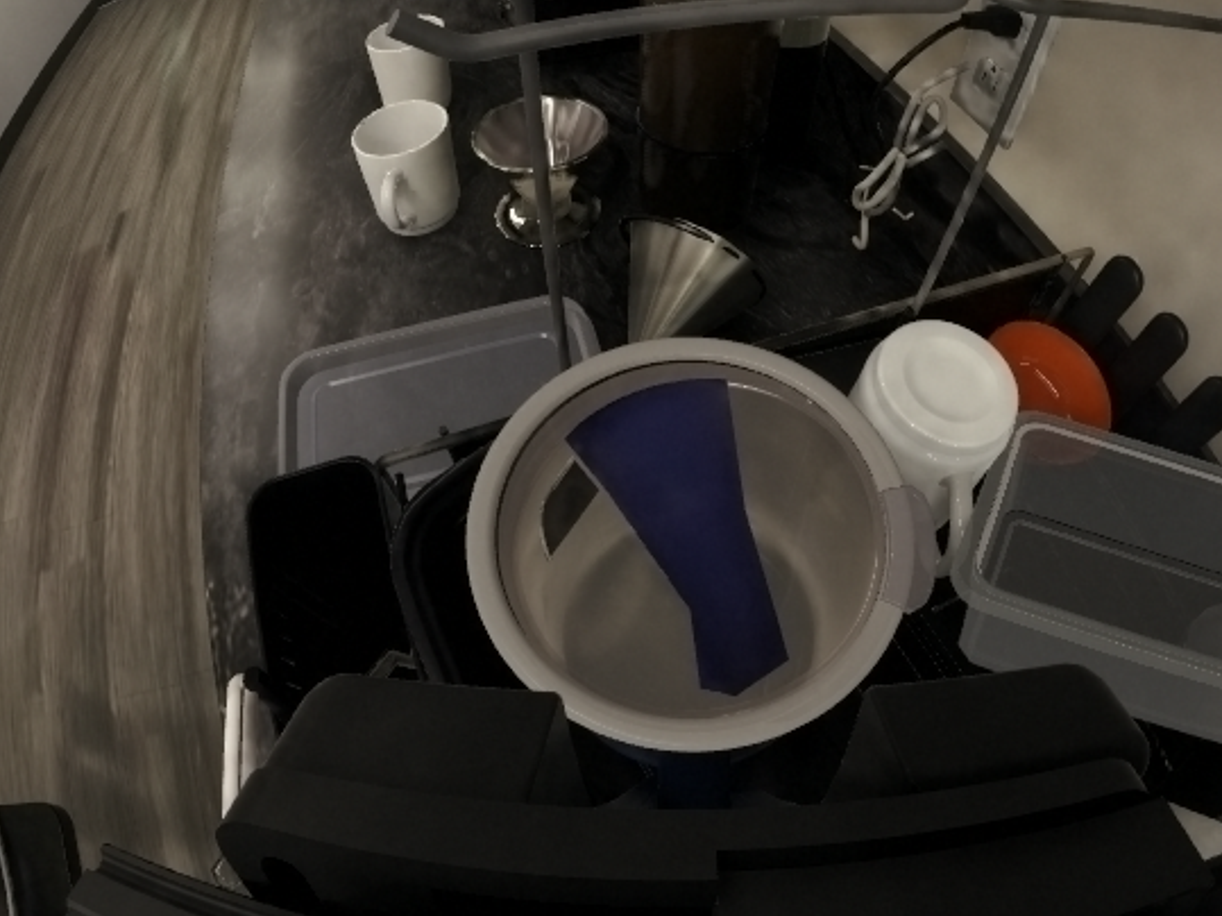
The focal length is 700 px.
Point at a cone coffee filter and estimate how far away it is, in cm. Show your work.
Position in the image: (665, 266)
Edges: (630, 277), (757, 267)
Size in pixels = √((757 − 630)² + (277 − 267)²) = 127 px
True size ≈ 8.1 cm
Depth = focal length × true size ÷ size in pixels = 700 × 8.1 ÷ 127 = 44.6 cm
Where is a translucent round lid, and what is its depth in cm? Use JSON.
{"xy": [617, 515], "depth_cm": 14.6}
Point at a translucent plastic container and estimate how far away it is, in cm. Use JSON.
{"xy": [1146, 629], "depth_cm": 28.1}
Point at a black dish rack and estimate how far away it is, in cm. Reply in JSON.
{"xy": [973, 298], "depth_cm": 34.2}
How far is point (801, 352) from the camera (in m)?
0.314
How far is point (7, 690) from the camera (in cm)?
96.9
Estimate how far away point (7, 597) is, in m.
1.090
